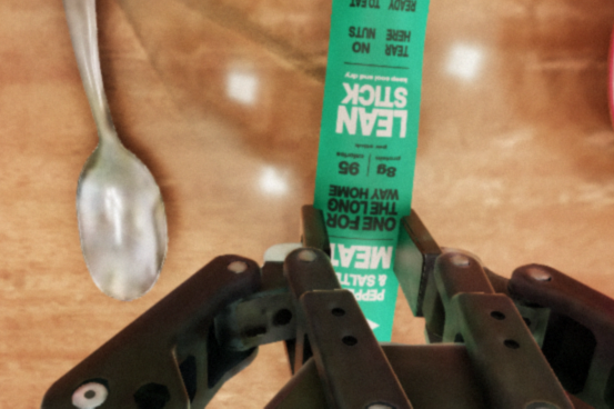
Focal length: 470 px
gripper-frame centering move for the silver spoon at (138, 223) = Left: 9.1 cm, then down: 1.4 cm
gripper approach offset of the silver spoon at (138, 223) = 3.7 cm
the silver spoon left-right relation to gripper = Left
